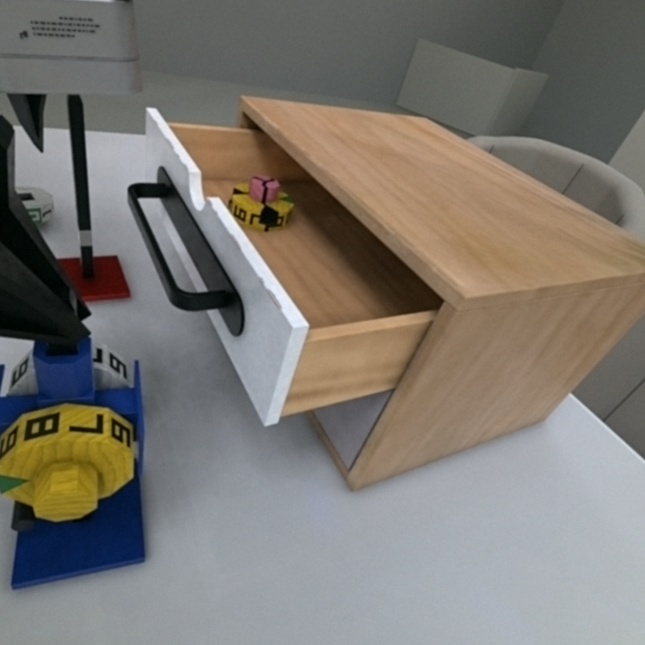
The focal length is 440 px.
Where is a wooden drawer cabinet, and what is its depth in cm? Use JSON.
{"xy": [377, 301], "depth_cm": 37.2}
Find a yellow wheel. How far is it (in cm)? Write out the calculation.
Location: (69, 440)
Opposite edges: (63, 404), (63, 519)
Span in pixels = 519 - 404 = 115 px
Physical span ≈ 5.5 cm
Distance from the camera = focal length · physical span / span in pixels = 440 · 5.5 / 115 = 21.0 cm
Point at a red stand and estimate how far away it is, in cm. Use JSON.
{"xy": [86, 278], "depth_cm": 49.2}
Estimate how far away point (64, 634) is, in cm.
25.9
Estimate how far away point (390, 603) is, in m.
0.311
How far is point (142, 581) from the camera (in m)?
0.288
